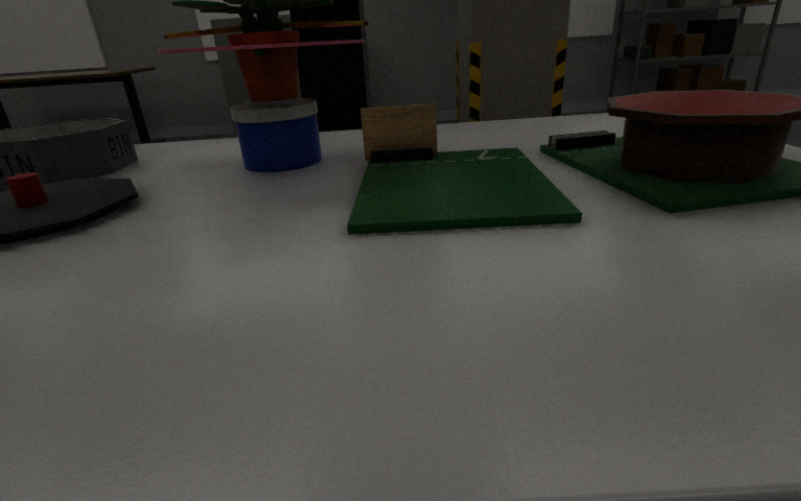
Estimate the distance from the camera to the blue cylinder.
45.8 cm.
Which is further into the scene, the riser or the thin rectangular board at (390,134)?
The thin rectangular board.
How about the blue cylinder, does it exceed 4.8 cm across? Return a boolean.
True
What depth does the camera see the leaf at (193,34) at?
44.9 cm.
